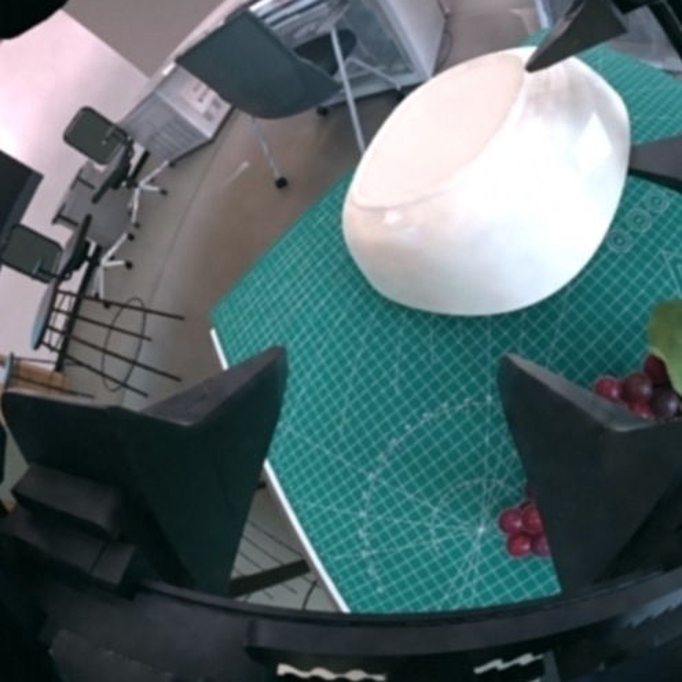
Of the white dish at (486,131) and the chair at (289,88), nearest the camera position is the white dish.
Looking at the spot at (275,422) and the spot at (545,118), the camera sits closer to the spot at (275,422).
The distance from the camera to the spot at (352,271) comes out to 337 mm.
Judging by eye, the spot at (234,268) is 1689 mm from the camera.
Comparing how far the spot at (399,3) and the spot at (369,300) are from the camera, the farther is the spot at (399,3).
